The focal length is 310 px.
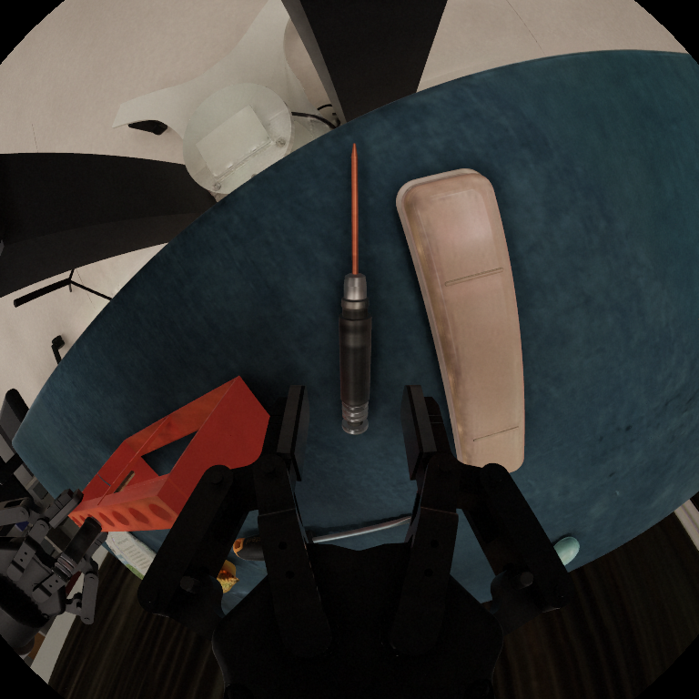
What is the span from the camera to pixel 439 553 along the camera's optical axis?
0.233 feet

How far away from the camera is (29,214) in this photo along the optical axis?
0.199m

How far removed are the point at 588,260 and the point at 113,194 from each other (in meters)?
0.582

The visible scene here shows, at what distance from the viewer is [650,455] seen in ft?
0.663

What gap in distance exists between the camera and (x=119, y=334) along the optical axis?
0.191 metres

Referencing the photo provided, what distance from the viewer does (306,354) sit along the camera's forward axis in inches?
7.24

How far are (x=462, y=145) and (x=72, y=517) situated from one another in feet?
1.199

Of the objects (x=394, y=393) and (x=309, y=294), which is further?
(x=394, y=393)

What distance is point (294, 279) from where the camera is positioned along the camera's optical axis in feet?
0.543

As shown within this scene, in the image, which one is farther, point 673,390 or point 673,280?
point 673,390

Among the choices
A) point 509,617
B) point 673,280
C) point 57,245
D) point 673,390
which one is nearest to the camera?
point 509,617

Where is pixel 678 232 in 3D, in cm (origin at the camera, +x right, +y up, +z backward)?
(23.6, 8.4, -12.0)

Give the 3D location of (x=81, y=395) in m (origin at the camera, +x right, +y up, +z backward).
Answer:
(-0.266, -0.046, -0.226)

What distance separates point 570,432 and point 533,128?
212mm

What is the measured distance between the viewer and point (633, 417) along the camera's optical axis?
184 millimetres

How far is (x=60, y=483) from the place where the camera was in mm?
332

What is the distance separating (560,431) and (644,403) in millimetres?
95
